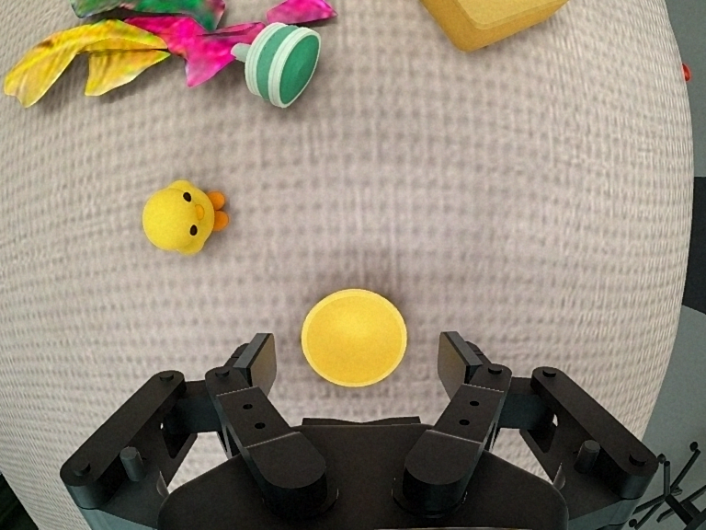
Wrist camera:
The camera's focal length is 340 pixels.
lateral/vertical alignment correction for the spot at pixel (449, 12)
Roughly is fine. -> 4cm right and 16cm up should do it.
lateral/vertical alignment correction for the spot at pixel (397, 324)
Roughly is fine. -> 2cm right and 1cm up should do it.
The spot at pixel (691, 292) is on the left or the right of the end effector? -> Pretty sure it's right.
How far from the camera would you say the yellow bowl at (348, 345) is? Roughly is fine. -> The yellow bowl at (348, 345) sits about 18cm away.
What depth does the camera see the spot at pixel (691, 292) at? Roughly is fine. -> Depth: 24cm.
